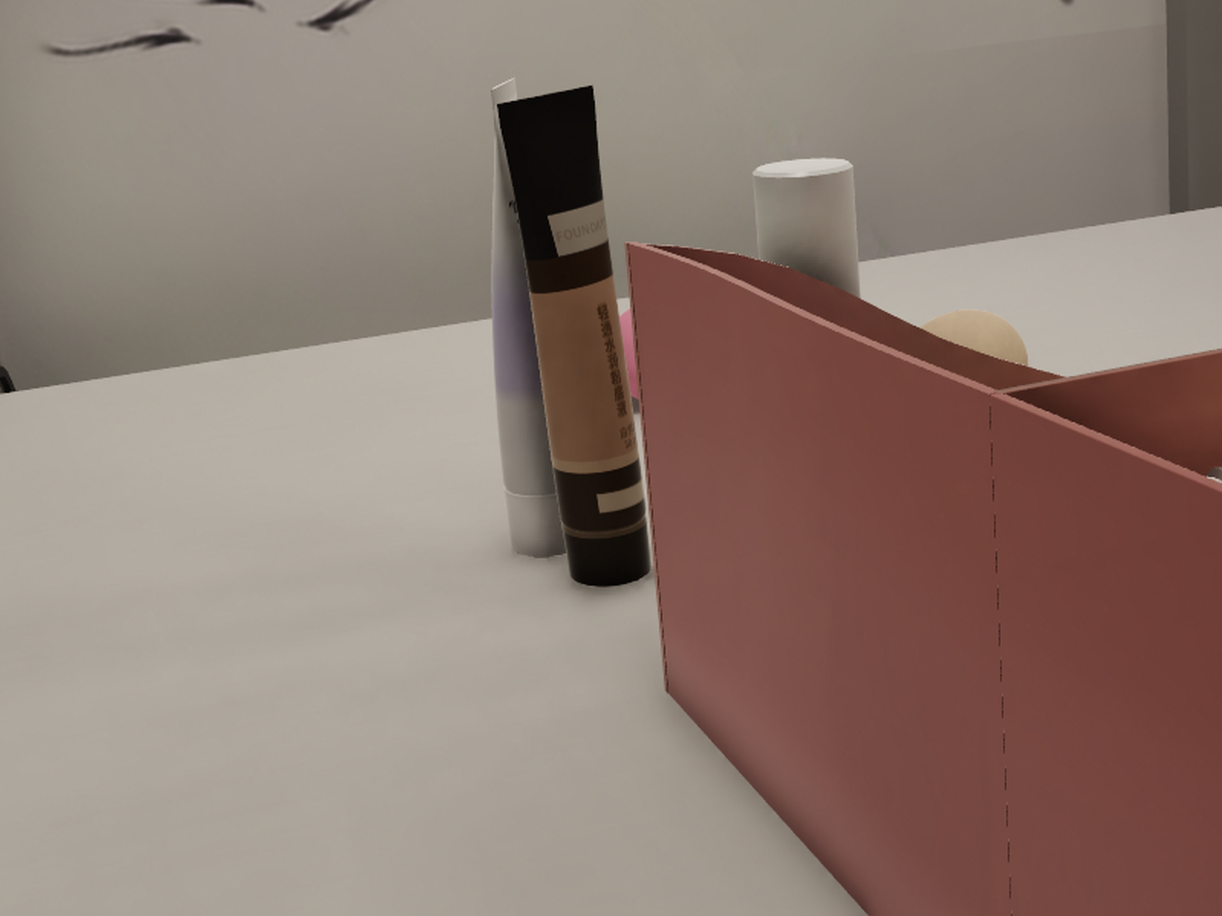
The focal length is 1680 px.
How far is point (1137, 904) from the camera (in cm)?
22.0
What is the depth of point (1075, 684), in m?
0.227
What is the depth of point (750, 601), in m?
0.345
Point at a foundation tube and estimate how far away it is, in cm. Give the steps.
Location: (583, 465)
Edges: (544, 95), (607, 531)
Apparent span = √((607 − 544)² + (531 − 95)²) = 441 px
Actual span ≈ 12.3 cm
Distance from the camera = focal length × actual span ÷ apparent span = 1680 × 12.3 ÷ 441 = 46.9 cm
